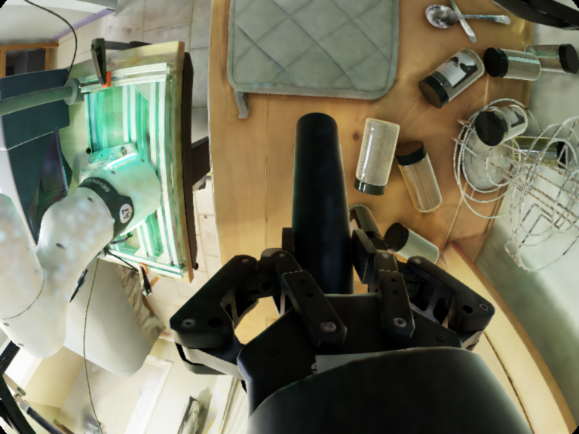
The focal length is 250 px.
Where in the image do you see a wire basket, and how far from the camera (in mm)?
(473,168), 293 mm

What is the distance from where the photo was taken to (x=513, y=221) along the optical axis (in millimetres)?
307

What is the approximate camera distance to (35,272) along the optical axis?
6.94 inches

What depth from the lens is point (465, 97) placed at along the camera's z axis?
25.6cm

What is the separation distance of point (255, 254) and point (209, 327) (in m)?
0.330

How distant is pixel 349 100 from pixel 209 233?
1.359 metres

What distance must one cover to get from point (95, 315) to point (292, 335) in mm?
1818

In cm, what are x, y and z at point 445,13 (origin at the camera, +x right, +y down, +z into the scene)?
(20.8, -27.1, 20.0)

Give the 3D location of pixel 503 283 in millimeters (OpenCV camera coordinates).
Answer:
(387, 120, 313)

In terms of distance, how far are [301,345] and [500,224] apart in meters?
0.479

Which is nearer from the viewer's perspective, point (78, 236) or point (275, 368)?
point (275, 368)

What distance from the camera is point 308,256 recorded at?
6.11 inches

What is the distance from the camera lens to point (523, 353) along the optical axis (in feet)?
0.532

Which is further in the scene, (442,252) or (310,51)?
(442,252)

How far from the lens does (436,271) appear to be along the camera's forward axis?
0.364 feet

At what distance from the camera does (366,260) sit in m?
0.137

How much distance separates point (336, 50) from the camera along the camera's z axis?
9.64 inches

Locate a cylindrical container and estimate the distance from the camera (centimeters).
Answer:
[368, 169], 28.3 centimeters

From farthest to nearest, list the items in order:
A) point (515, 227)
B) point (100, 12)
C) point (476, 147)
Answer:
point (100, 12), point (515, 227), point (476, 147)
